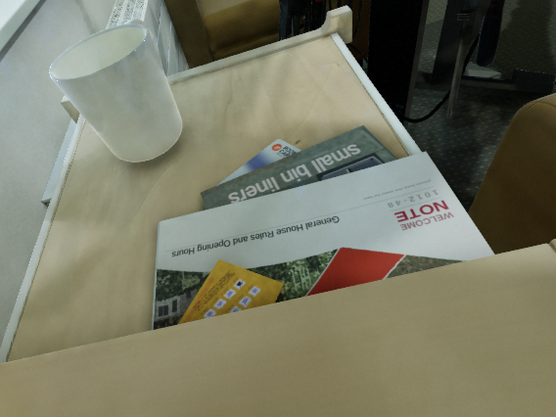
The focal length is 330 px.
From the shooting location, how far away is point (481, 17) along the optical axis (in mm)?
462

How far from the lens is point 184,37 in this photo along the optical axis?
1295 mm

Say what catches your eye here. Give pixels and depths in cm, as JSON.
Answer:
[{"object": "dark rectangular packet", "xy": [317, 167], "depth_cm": 28.4}, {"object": "plastic card", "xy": [263, 160], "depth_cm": 30.7}, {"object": "white mug", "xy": [113, 86], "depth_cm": 26.8}]

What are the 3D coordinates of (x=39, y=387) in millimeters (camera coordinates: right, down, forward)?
(-132, 99, 166)

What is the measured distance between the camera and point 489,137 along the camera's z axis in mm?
1254

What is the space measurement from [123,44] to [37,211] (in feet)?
0.971

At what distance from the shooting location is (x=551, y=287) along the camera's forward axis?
161 mm

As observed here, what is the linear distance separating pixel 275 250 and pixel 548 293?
14.6 cm

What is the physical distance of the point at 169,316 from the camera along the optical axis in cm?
21.2

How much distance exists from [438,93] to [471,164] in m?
0.426

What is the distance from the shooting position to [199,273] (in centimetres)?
23.1

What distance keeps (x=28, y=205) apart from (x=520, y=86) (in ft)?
4.944

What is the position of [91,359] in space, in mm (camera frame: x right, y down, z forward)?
(-105, 85, 172)

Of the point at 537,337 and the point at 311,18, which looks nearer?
the point at 537,337

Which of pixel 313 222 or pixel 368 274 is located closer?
pixel 368 274

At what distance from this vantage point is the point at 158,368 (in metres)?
0.163

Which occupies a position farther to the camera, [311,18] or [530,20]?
[530,20]

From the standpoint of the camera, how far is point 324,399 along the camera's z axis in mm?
143
